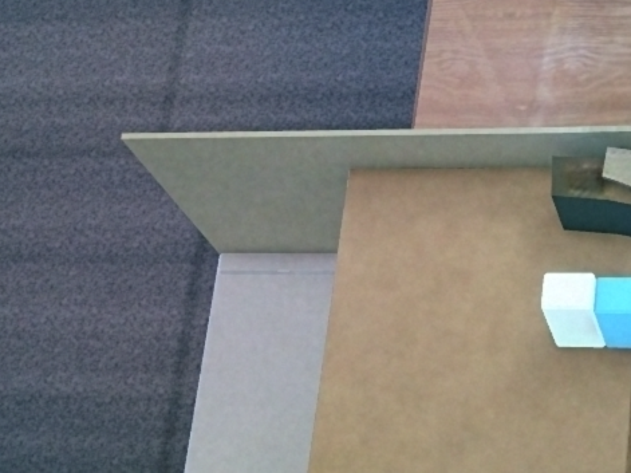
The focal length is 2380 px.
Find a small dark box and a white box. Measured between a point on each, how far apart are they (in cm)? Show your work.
Small dark box: at (603, 193), depth: about 183.4 cm
White box: at (560, 292), depth: about 178.9 cm
Gap in the image plane: about 8.4 cm
Depth gap = 183.4 - 178.9 = 4.5 cm
Straight-line distance = sqrt(gap in the image plane^2 + depth gap^2) = sqrt(8.4^2 + 4.5^2) = 9.5 cm
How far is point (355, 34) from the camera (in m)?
3.081
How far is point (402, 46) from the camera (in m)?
3.052
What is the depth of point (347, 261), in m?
1.936
